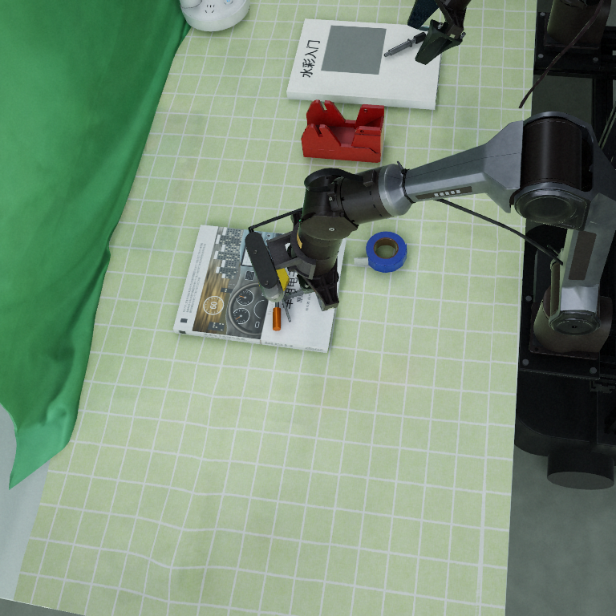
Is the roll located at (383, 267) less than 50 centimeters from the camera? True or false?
false
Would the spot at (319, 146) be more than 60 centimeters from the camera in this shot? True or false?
true
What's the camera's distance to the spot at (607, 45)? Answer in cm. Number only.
136.8
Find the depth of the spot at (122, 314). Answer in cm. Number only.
116.5
